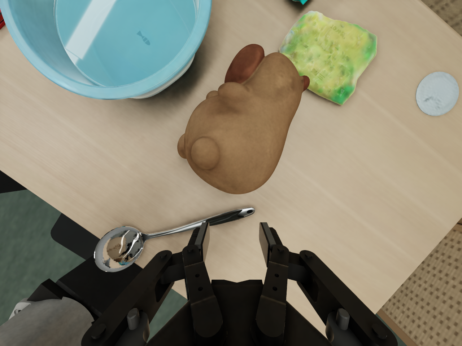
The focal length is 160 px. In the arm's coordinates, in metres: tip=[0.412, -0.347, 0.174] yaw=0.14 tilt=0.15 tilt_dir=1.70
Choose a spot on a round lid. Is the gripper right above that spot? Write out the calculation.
Round lid: pixel (436, 91)
Going straight down, the gripper lands at: (232, 198)
Error right in the picture ~ 0.365 m
Error up in the picture ~ 0.198 m
Picture right, in the arm's axes = (cos(yaw), sin(yaw)) = (cos(0.14), sin(0.14)) = (0.990, 0.140)
Picture up, in the arm's axes = (-sin(yaw), cos(yaw)) = (-0.140, 0.990)
Move = error right * picture right + error up * picture up = 0.365 * (0.990, 0.140) + 0.198 * (-0.140, 0.990) = (0.334, 0.247) m
Goal = tip + move = (0.412, -0.347) + (0.334, 0.247) = (0.746, -0.100) m
Length of the move = sqrt(0.334**2 + 0.247**2) = 0.415 m
Lined up (within 0.02 m)? 0.415 >= 0.02, so no
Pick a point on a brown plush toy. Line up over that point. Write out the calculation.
Brown plush toy: pixel (258, 122)
Going straight down, the gripper lands at: (232, 198)
Error right in the picture ~ 0.027 m
Error up in the picture ~ 0.116 m
Picture right, in the arm's axes = (cos(yaw), sin(yaw)) = (cos(0.14), sin(0.14)) = (0.990, 0.140)
Picture up, in the arm's axes = (-sin(yaw), cos(yaw)) = (-0.140, 0.990)
Move = error right * picture right + error up * picture up = 0.027 * (0.990, 0.140) + 0.116 * (-0.140, 0.990) = (0.010, 0.119) m
Goal = tip + move = (0.412, -0.347) + (0.010, 0.119) = (0.422, -0.228) m
Length of the move = sqrt(0.010**2 + 0.119**2) = 0.119 m
Lined up already (within 0.02 m)? 0.119 >= 0.02, so no
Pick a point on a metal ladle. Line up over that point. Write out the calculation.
Metal ladle: pixel (119, 239)
Going straight down, the gripper lands at: (232, 198)
Error right in the picture ~ -0.211 m
Error up in the picture ~ -0.075 m
Picture right, in the arm's axes = (cos(yaw), sin(yaw)) = (cos(0.14), sin(0.14)) = (0.990, 0.140)
Picture up, in the arm's axes = (-sin(yaw), cos(yaw)) = (-0.140, 0.990)
Move = error right * picture right + error up * picture up = -0.211 * (0.990, 0.140) + (-0.075) * (-0.140, 0.990) = (-0.198, -0.104) m
Goal = tip + move = (0.412, -0.347) + (-0.198, -0.104) = (0.214, -0.451) m
Length of the move = sqrt((-0.198)**2 + (-0.104)**2) = 0.224 m
Lined up already (within 0.02 m)? 0.224 >= 0.02, so no
